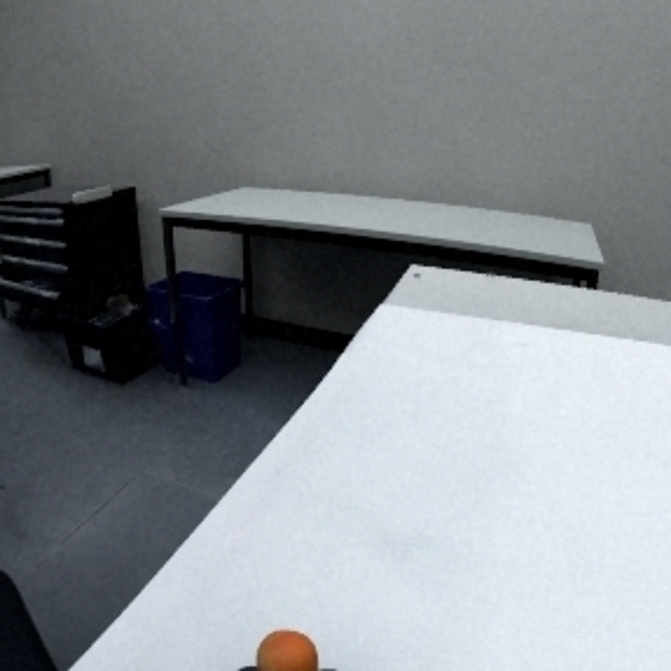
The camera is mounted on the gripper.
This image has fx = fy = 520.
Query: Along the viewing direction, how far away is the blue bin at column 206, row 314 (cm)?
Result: approx. 203 centimetres
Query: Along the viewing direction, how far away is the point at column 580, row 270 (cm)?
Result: approx. 134 centimetres
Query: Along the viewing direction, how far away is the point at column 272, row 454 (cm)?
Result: approx. 27 centimetres
